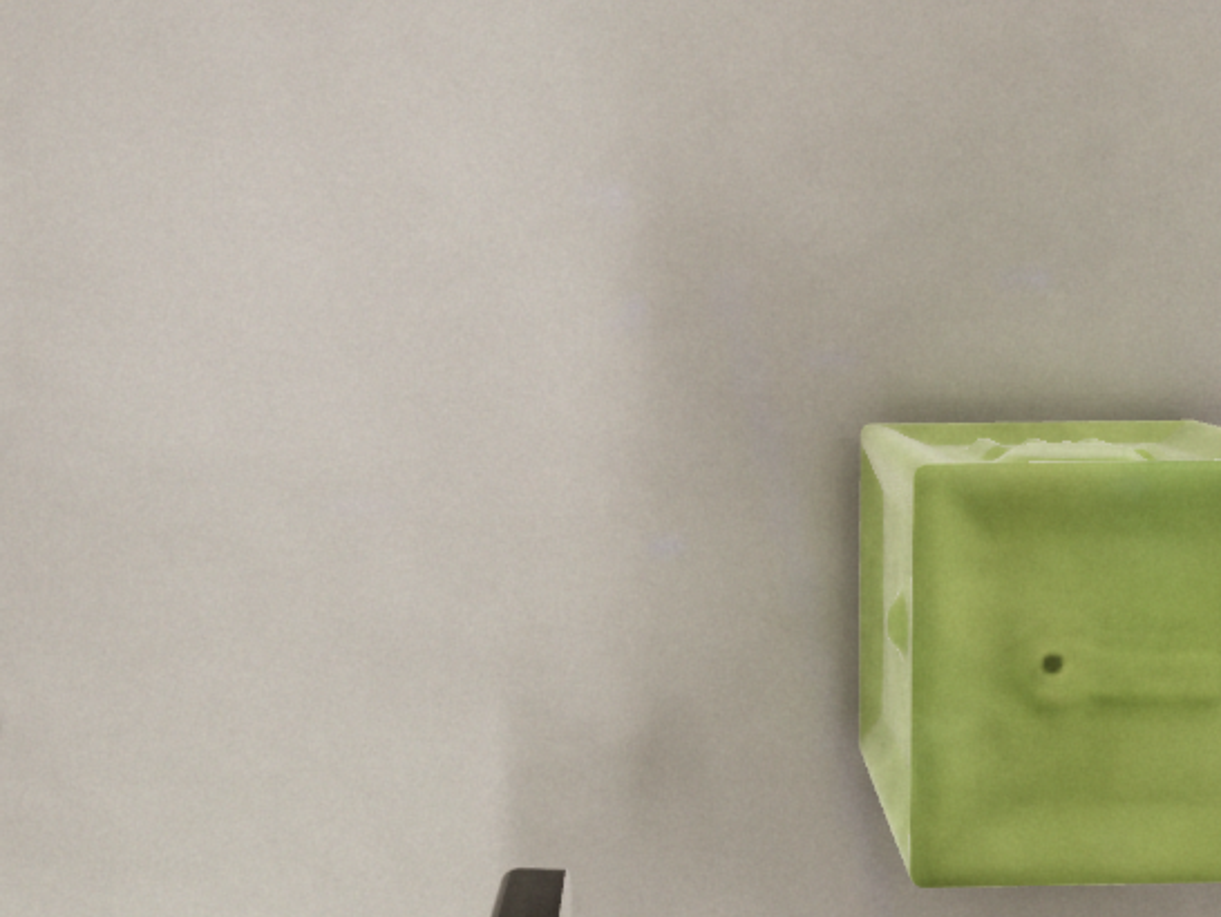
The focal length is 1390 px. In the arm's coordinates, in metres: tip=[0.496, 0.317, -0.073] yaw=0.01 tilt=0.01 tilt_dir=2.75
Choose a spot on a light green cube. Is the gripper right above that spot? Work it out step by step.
Light green cube: at (1000, 698)
Going straight down, the gripper lands at: (918, 867)
Gap right in the picture ≈ 0.009 m
Gap up in the picture ≈ 0.021 m
Picture right, in the arm's axes = (cos(yaw), sin(yaw)) = (cos(0.01), sin(0.01)) = (1.000, 0.010)
Picture up, in the arm's axes = (-sin(yaw), cos(yaw)) = (-0.010, 1.000)
Move = gap right × picture right + gap up × picture up = 0.009 × (1.000, 0.010) + 0.021 × (-0.010, 1.000) = (0.009, 0.021) m
Target = tip + move = (0.496, 0.317) + (0.009, 0.021) = (0.505, 0.338) m
Length of the move = √(0.009² + 0.021²) = 0.023 m
Lined up (within 0.02 m)? 0.023 ≥ 0.02, so no
